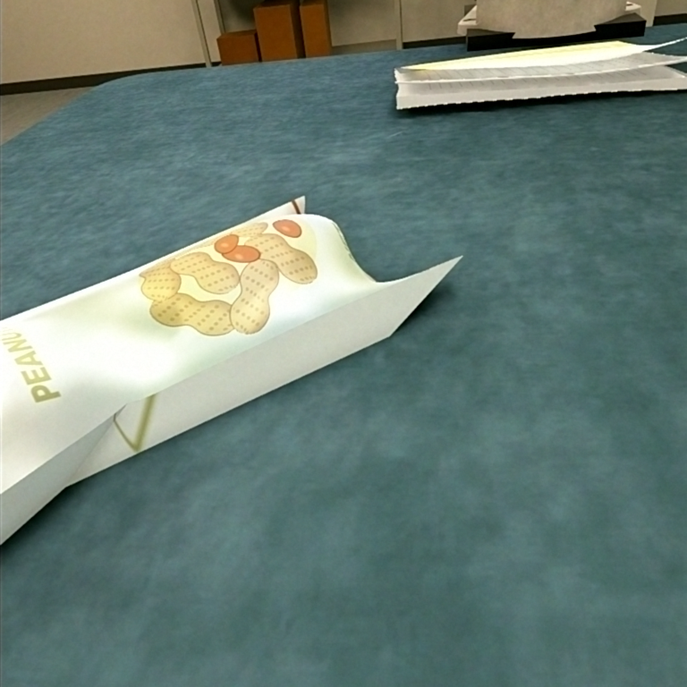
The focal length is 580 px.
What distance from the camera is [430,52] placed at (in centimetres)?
62.3

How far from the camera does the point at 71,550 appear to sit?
0.546ft

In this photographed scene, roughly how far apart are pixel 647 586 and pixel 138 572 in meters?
0.130

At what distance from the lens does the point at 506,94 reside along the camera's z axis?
0.433 meters

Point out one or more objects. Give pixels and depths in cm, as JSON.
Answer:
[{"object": "white nut snack bag", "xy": [283, 261], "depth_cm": 22.5}]

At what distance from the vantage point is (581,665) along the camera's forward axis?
12.8 centimetres

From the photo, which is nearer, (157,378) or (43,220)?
(157,378)

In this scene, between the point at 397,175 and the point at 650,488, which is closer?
the point at 650,488

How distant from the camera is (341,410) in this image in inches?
7.87

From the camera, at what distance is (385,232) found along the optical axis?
30.2 cm

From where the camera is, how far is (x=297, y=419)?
19.9 cm

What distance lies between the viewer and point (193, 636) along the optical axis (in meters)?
0.142

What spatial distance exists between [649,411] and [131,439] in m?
0.166

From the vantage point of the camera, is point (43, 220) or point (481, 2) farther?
point (481, 2)

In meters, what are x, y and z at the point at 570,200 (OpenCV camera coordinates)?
(0.119, -0.075, 0.307)

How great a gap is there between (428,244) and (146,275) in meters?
0.134

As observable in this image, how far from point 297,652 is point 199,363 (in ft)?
0.319

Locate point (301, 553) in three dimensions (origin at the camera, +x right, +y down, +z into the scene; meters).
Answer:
(-0.011, 0.057, 0.157)
